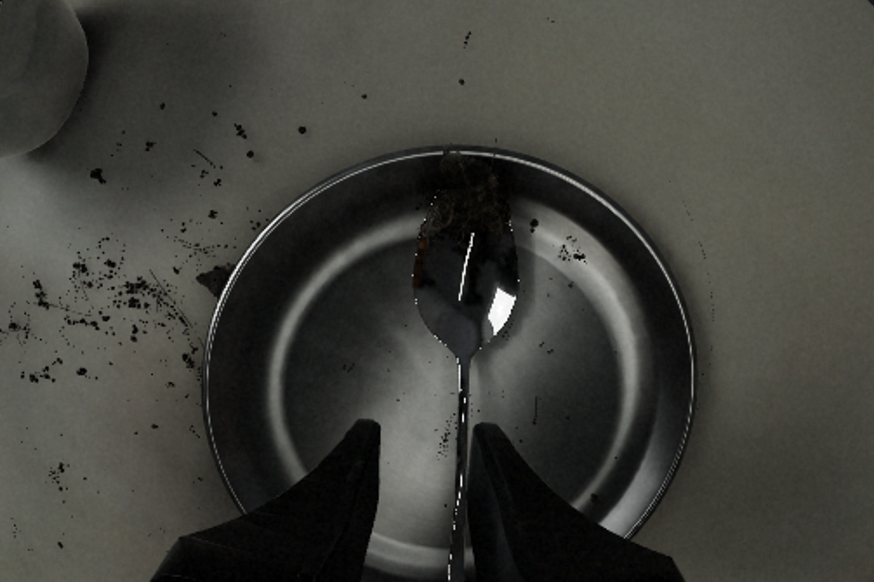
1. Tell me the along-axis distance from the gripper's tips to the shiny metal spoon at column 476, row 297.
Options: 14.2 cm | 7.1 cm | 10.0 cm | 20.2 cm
7.1 cm
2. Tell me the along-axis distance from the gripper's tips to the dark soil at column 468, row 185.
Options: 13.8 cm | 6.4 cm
6.4 cm
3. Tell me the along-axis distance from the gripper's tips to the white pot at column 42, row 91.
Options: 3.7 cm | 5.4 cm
5.4 cm
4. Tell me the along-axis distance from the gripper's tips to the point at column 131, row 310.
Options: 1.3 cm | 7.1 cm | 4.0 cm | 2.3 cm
7.1 cm
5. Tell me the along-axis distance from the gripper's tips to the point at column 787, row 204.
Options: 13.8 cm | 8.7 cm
8.7 cm
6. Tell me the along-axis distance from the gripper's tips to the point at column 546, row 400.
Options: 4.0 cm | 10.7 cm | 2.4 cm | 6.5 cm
6.5 cm
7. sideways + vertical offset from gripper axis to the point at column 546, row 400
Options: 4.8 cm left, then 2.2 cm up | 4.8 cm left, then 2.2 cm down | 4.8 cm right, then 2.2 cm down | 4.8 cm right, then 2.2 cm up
4.8 cm right, then 2.2 cm down
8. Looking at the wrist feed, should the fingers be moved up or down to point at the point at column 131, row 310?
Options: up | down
up
